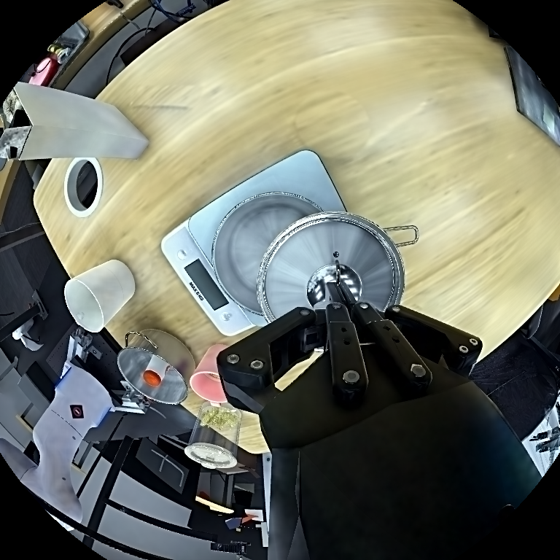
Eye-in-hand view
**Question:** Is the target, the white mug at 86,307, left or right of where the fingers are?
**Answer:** left

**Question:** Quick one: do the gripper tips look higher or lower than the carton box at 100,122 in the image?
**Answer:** lower

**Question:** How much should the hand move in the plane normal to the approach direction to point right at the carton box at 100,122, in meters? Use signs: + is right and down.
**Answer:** [-0.213, -0.163]

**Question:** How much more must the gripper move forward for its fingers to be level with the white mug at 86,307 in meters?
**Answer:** 0.030

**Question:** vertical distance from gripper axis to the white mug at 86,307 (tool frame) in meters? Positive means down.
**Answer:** 0.047

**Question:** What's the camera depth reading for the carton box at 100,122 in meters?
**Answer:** 0.128

